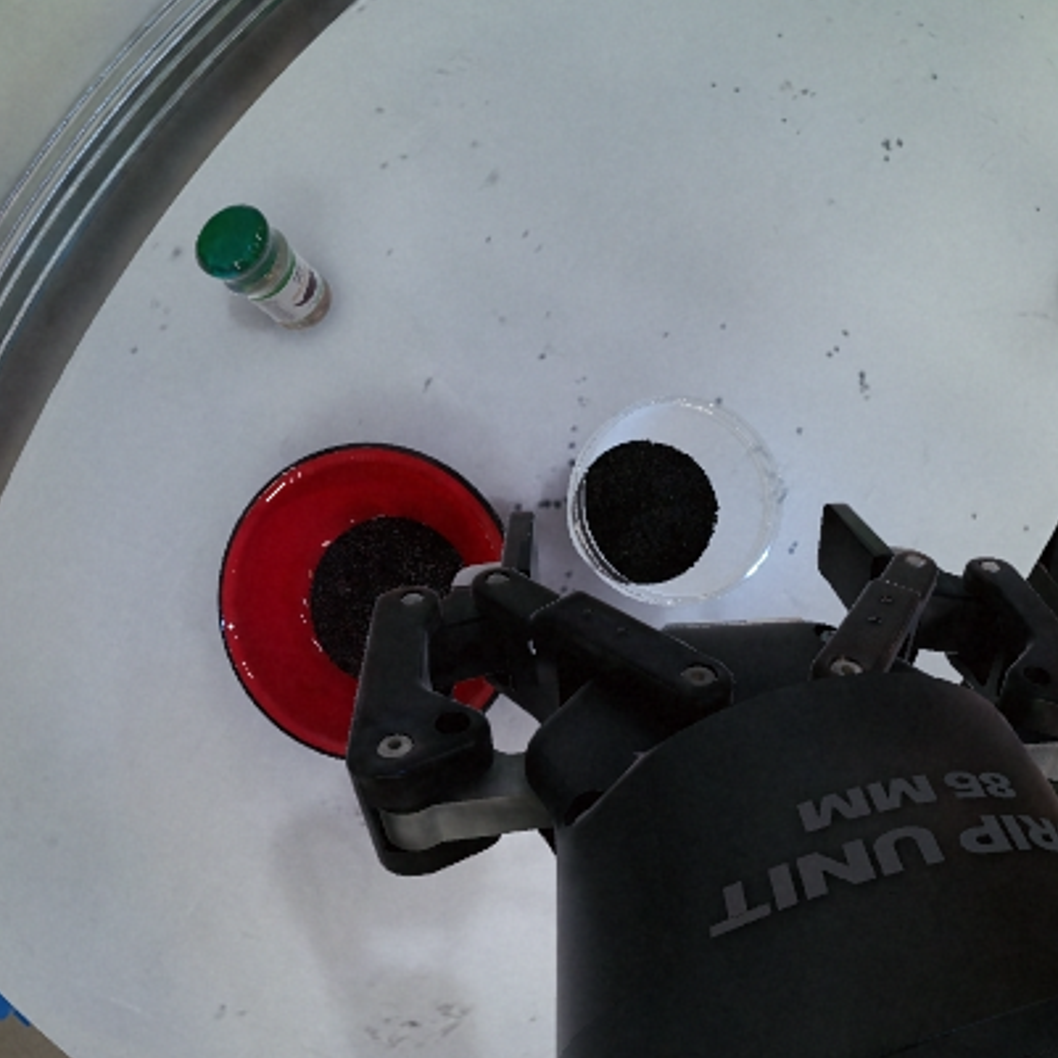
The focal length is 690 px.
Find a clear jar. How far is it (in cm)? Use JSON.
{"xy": [753, 521], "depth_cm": 22.5}
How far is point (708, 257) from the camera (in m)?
0.347
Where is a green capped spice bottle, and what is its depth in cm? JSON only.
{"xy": [291, 302], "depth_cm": 32.4}
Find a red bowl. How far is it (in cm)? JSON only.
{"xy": [310, 499], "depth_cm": 34.2}
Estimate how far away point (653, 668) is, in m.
0.111
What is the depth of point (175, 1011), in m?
0.429
